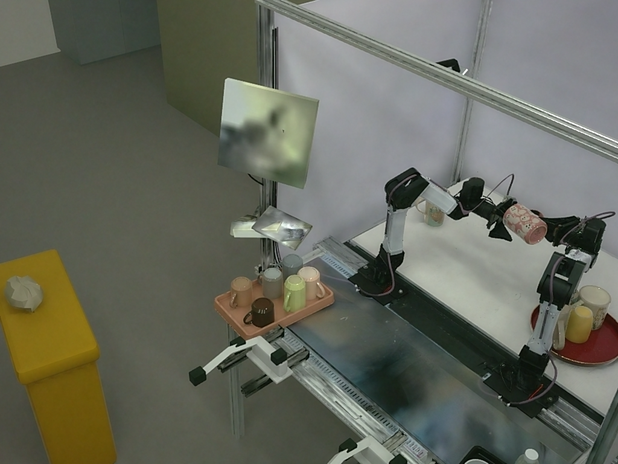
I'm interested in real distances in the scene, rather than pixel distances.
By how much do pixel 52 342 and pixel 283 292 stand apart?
791mm

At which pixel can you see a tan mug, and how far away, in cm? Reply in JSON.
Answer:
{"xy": [240, 286], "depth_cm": 231.6}

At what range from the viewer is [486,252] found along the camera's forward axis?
2652 millimetres

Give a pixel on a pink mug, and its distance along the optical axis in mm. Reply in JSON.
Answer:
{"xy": [527, 220], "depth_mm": 2209}

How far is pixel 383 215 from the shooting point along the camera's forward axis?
2.910m

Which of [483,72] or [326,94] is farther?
[483,72]

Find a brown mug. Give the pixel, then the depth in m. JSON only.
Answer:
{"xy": [266, 317], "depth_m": 2.248}

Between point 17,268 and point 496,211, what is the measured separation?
1.762 meters

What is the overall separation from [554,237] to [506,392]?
512mm

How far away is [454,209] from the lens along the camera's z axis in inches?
93.41

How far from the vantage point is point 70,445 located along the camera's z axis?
8.334ft

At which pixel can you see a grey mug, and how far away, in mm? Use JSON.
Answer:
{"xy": [273, 278], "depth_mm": 2339}

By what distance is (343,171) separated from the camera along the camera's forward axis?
8.494 ft

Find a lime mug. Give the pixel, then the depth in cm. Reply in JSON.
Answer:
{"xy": [299, 286], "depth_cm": 227.9}

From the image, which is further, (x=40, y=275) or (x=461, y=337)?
(x=40, y=275)

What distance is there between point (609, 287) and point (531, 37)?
95.7 cm

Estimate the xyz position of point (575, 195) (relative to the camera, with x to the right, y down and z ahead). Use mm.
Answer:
(1029, -141, 2699)

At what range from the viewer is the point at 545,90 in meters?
2.624

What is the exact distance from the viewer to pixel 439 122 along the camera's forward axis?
2.858m

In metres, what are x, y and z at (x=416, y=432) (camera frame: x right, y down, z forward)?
(0.306, 0.570, 1.986)

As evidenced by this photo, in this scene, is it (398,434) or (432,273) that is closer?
(398,434)

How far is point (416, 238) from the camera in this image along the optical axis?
2708 mm
